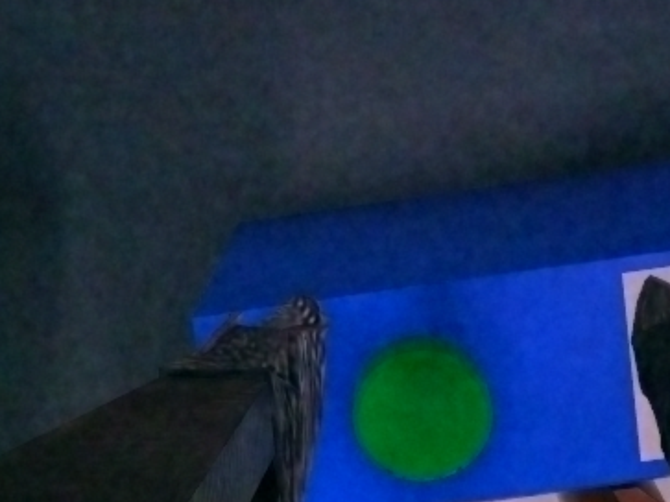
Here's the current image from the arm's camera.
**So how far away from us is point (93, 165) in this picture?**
Around 26.9 centimetres.

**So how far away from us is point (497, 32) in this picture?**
Around 25.8 centimetres.

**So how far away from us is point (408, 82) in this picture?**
Around 26.1 centimetres.

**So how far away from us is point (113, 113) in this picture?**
Around 26.6 centimetres.

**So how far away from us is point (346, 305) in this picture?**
Around 20.0 centimetres.

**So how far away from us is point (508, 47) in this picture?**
Around 25.9 centimetres.

